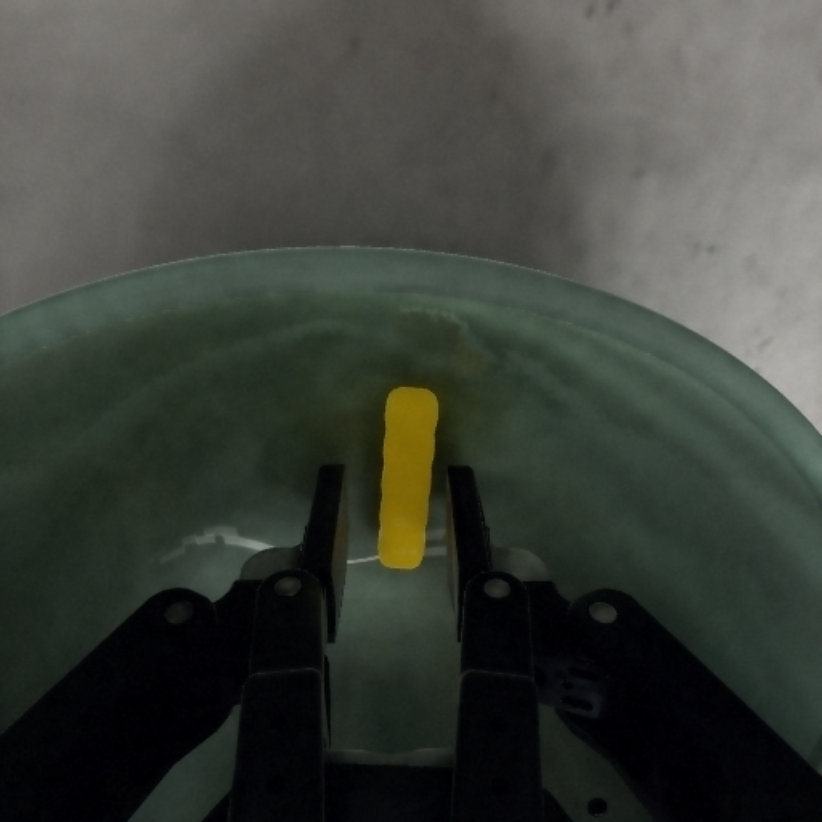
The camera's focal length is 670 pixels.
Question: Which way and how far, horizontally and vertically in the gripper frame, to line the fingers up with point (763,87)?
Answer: right: 7.9 centimeters, then up: 9.1 centimeters

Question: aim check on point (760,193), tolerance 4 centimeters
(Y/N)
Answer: N

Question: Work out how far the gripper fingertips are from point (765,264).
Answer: 10.6 centimeters

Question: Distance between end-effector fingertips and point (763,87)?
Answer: 12.3 centimeters

